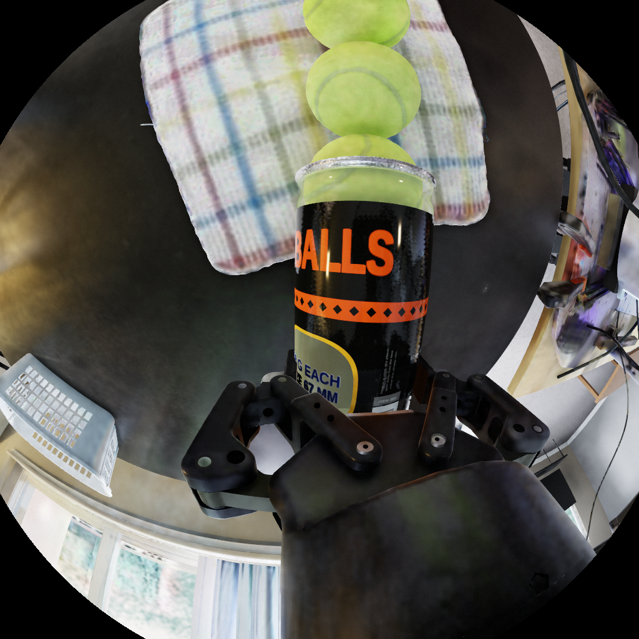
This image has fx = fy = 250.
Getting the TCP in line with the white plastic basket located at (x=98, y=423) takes 37.3 cm to the left and 15.9 cm down.
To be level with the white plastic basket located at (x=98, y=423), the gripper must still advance 7.3 cm.
